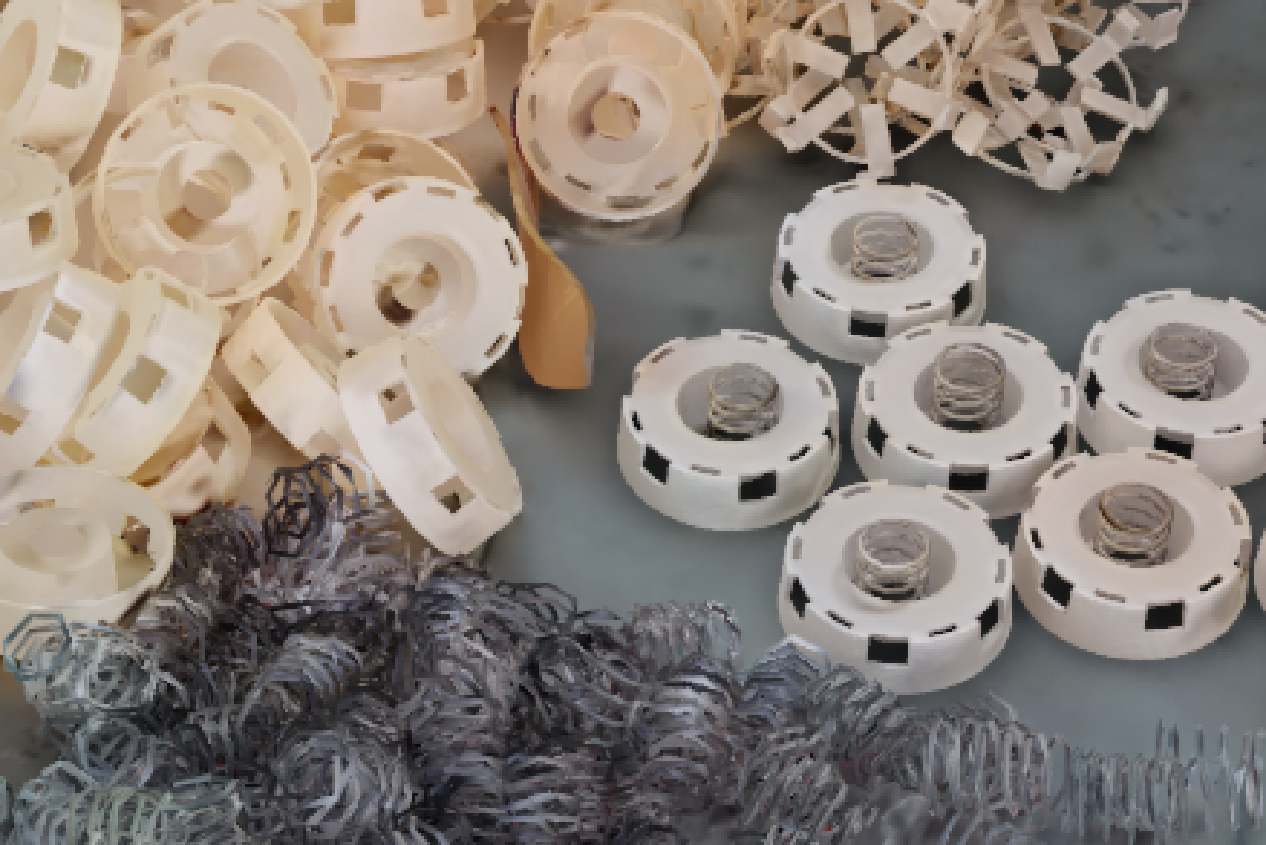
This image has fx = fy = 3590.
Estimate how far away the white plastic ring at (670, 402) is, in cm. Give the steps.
Actual size ~ 6.9 cm
Edges: (620, 429), (838, 429)
Size in pixels = 838 - 620 = 218 px
Distance = focal length * actual size / size in pixels = 3590 * 6.9 / 218 = 113.6 cm
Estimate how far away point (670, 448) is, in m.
1.055
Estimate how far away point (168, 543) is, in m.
0.997
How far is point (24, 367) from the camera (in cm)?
101.8
